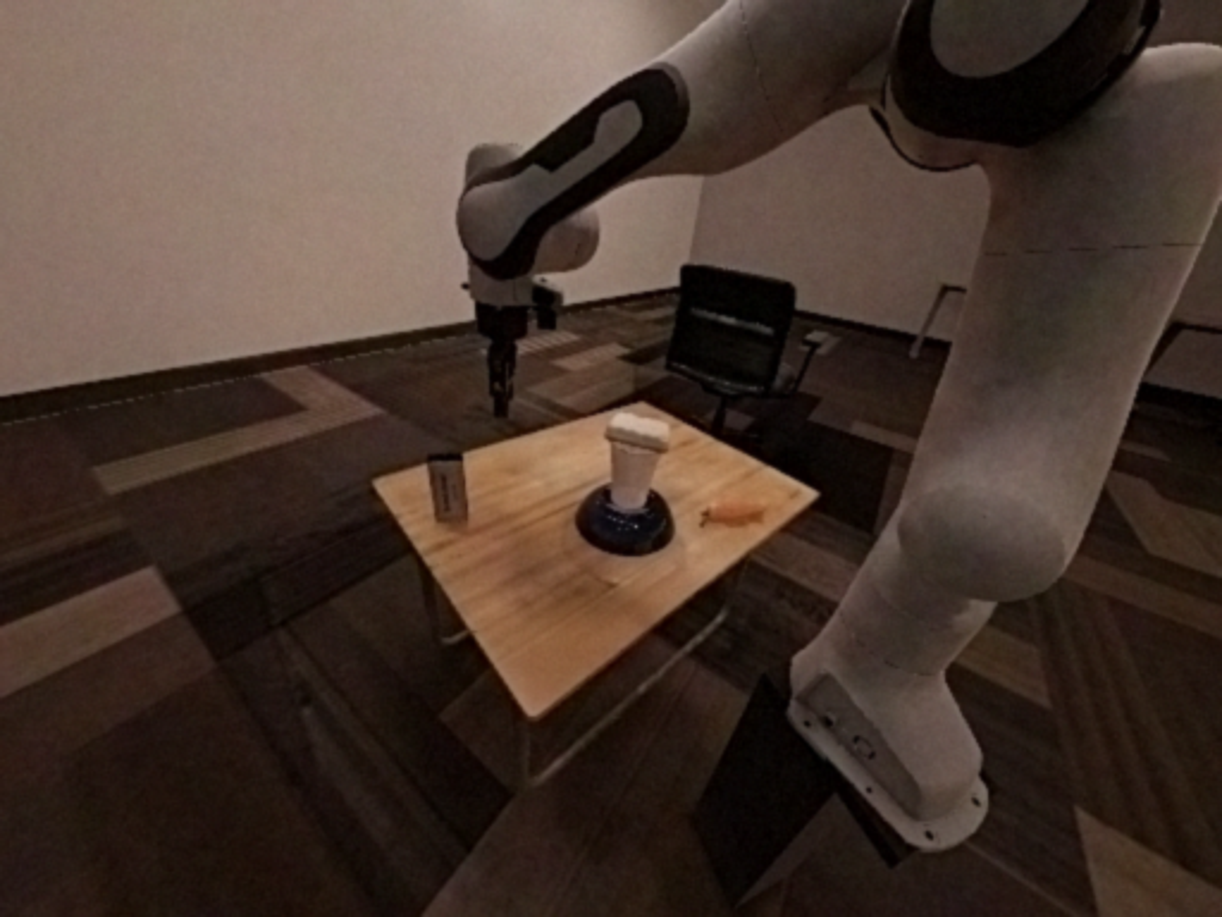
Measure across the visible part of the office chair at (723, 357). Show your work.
Actual size: about 55.6 cm
Edges: (668, 346), (804, 375)
Size in pixels = sqrt((804 - 668)^2 + (375 - 346)^2) = 139 px
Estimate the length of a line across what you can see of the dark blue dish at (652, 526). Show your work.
Actual size: about 18.9 cm
Edges: (575, 514), (675, 526)
Size in pixels = sqrt((675 - 575)^2 + (526 - 514)^2) = 101 px
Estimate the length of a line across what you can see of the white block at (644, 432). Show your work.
Actual size: about 10.7 cm
Edges: (609, 424), (670, 439)
Size in pixels = sqrt((670 - 609)^2 + (439 - 424)^2) = 63 px
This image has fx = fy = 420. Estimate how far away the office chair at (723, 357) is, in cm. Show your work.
Distance from the camera = focal length * actual size / size in pixels = 420 * 55.6 / 139 = 168.0 cm
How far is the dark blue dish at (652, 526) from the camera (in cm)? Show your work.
Distance from the camera = focal length * actual size / size in pixels = 420 * 18.9 / 101 = 78.6 cm
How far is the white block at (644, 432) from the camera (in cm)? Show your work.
Distance from the camera = focal length * actual size / size in pixels = 420 * 10.7 / 63 = 71.3 cm
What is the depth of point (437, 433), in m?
2.05
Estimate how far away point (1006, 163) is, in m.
0.28
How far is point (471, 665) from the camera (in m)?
1.08
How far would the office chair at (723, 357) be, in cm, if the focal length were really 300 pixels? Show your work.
Distance from the camera = focal length * actual size / size in pixels = 300 * 55.6 / 139 = 120.0 cm
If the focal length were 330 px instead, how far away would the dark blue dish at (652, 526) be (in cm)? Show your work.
Distance from the camera = focal length * actual size / size in pixels = 330 * 18.9 / 101 = 61.8 cm
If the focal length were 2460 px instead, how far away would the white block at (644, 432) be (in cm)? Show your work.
Distance from the camera = focal length * actual size / size in pixels = 2460 * 10.7 / 63 = 417.8 cm
